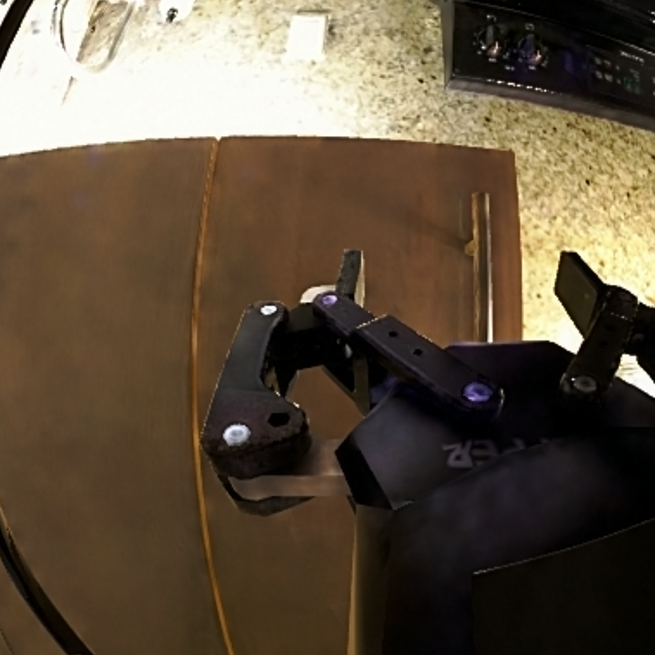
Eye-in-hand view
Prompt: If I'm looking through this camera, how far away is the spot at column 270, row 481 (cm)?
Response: 8.0 cm

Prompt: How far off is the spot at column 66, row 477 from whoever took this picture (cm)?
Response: 29.6 cm

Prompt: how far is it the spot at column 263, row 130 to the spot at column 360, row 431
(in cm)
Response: 62.4 cm

